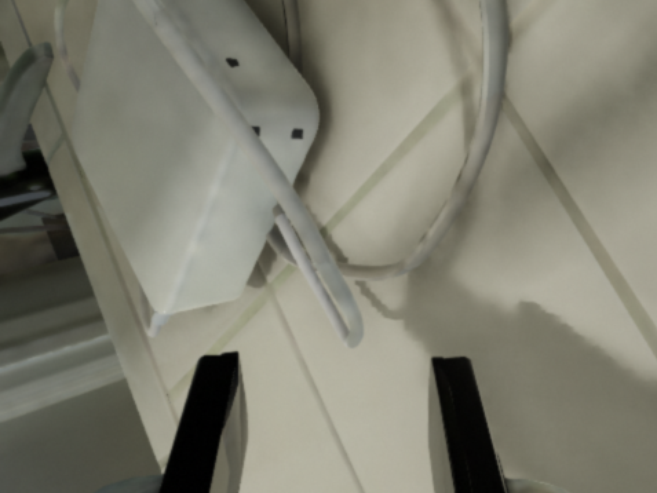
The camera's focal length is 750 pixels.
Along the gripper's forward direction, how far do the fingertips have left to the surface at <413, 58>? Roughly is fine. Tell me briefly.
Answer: Approximately 2 inches.
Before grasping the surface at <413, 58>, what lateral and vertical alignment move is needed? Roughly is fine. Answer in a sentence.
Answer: Shift it 1 inch to the right and 2 inches up.
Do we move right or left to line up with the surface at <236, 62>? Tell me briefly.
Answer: Easy: left.
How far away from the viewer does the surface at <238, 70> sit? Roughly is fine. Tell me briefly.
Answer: Close to 7 inches.
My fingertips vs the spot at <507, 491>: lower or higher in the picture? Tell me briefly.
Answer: In the picture, the fingertips appear higher than the spot at <507, 491>.
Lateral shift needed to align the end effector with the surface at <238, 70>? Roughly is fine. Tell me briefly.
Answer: Close to 1 inch to the left.
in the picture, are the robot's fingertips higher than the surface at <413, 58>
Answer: No.
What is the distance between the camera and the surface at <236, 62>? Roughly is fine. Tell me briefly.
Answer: Around 7 inches.
